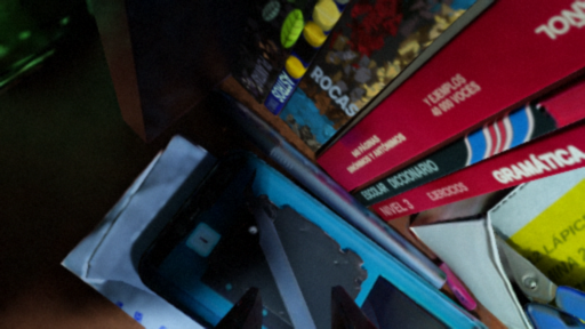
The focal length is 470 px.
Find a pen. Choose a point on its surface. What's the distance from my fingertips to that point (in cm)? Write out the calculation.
Where the fingertips would meet: at (294, 282), depth ≈ 14.1 cm
Pen: at (360, 215), depth ≈ 22.9 cm
Ahead = object depth − fingertip depth = 22.9 − 14.1 = 8.8 cm
Right of the fingertips ≈ 3.3 cm
Down from the fingertips ≈ -1.0 cm
Total distance = √(ahead² + right² + down²) = √(8.8² + 3.3² + (-1.0)²) = 9.5 cm
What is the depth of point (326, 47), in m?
0.17
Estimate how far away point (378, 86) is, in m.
0.16
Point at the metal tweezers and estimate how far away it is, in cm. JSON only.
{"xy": [285, 288], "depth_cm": 20.9}
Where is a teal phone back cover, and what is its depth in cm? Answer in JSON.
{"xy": [205, 208], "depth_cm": 21.5}
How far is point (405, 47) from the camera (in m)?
0.14
